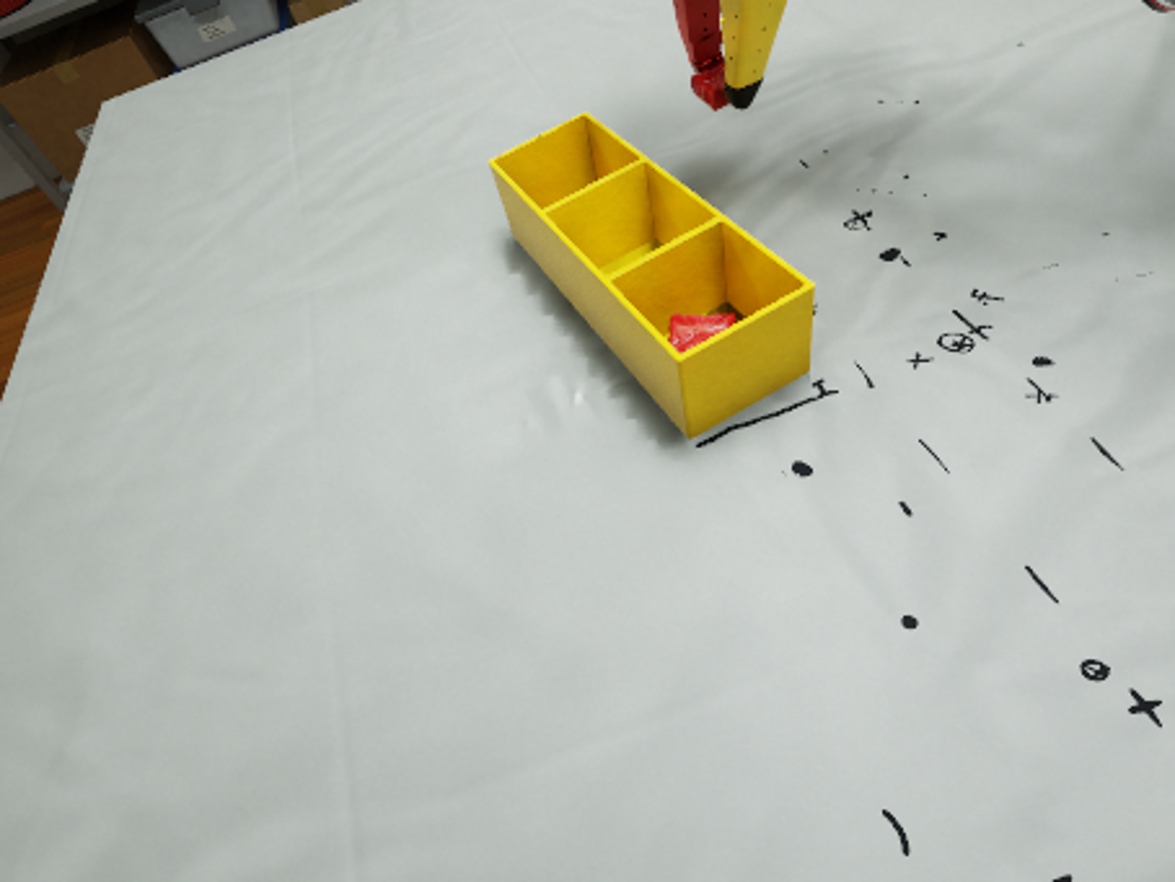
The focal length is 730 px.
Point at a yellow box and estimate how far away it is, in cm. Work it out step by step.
Pixel: (622, 285)
Endpoints: (586, 320), (715, 209)
Size in the image = √((715 − 586)² + (320 − 209)²) = 170 px
True size ≈ 6.2 cm
Distance from the camera = focal length × true size ÷ size in the image = 730 × 6.2 ÷ 170 = 26.6 cm
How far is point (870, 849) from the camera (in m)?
0.161
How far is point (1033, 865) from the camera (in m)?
0.152
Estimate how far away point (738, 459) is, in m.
0.232
